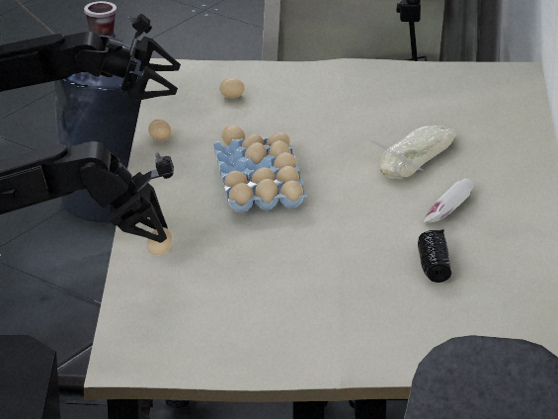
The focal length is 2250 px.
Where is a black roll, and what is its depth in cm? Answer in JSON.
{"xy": [431, 252], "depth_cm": 387.5}
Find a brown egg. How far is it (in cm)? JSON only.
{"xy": [155, 248], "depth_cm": 384.6}
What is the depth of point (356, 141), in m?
4.319
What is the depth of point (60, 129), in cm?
555.2
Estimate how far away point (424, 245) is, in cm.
390.4
